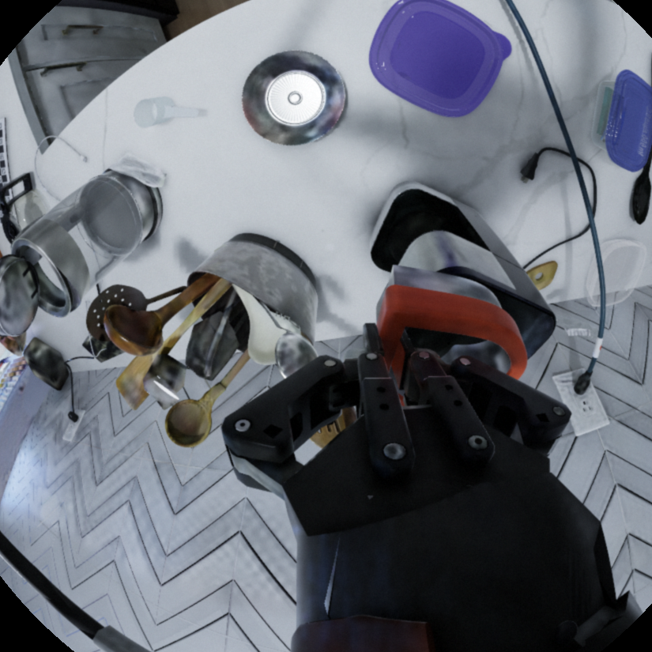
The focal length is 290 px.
1. Work out how far the round dish @ [303, 99] is from the camera's viewpoint.
308 mm
2. Find the depth of the glass container @ [86, 233].
277 mm
3. What's the range from the camera to the steel serving spoon @ [298, 353]?
305 mm
4. what is distance of the steel utensil pot @ [276, 280] to the camera
402 mm
5. Distance of the point at [190, 42] relative to the clear bag @ [139, 170]?
221 mm
